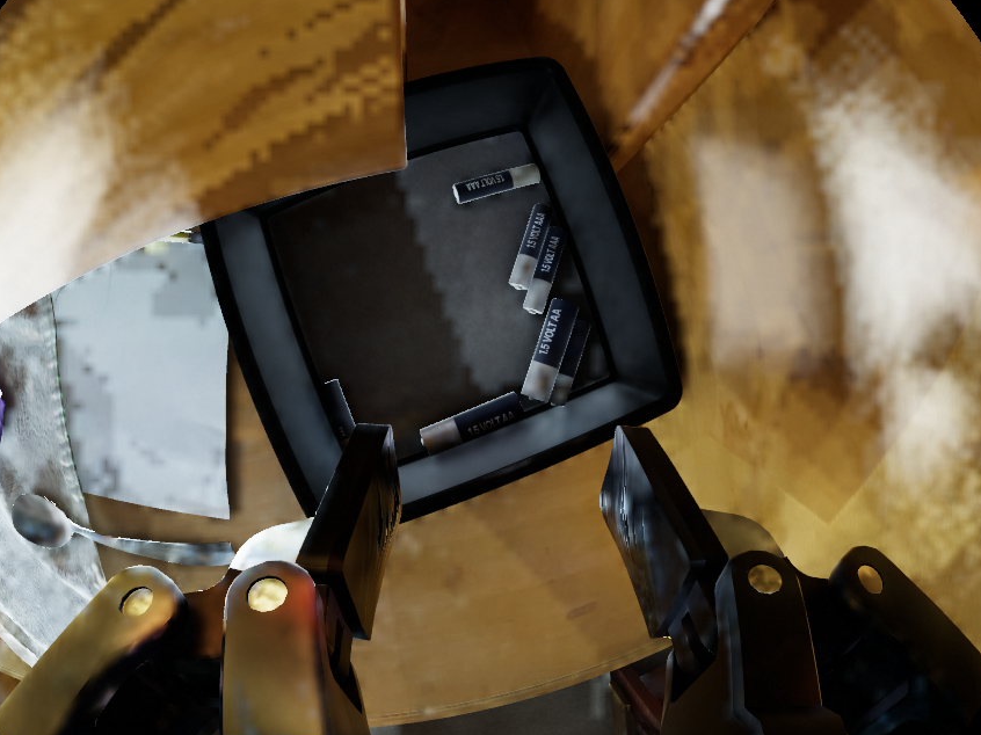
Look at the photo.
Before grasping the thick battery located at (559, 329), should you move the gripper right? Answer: yes
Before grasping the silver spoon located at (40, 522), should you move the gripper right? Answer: no
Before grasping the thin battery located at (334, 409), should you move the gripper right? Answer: no
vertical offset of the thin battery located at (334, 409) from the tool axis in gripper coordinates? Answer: down 1.7 inches
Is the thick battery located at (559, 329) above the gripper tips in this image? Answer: yes
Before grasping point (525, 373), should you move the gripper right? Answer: yes
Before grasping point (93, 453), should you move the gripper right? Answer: no
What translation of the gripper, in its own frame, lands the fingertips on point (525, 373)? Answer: right 0.7 inches, down 1.4 inches, forward 4.6 inches
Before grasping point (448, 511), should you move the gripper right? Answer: no
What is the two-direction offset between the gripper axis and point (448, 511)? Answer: left 0.9 inches, down 4.1 inches
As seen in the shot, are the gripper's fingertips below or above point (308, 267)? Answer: below
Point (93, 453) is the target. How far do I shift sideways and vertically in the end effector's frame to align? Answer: left 10.0 inches, down 2.8 inches
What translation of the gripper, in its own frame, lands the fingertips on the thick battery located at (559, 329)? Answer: right 1.3 inches, down 0.4 inches, forward 4.4 inches
